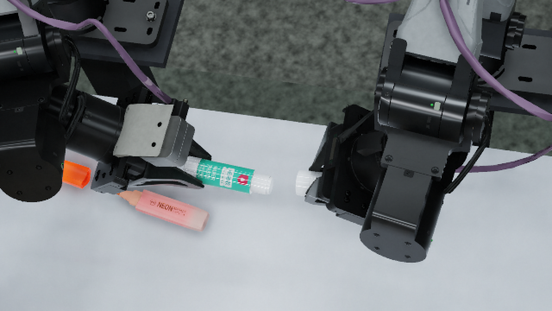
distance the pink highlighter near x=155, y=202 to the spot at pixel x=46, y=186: 23 cm
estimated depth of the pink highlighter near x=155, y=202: 116 cm
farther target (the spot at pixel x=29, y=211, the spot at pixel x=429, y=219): the spot at pixel x=29, y=211
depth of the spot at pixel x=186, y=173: 105 cm
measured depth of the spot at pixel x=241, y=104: 194 cm
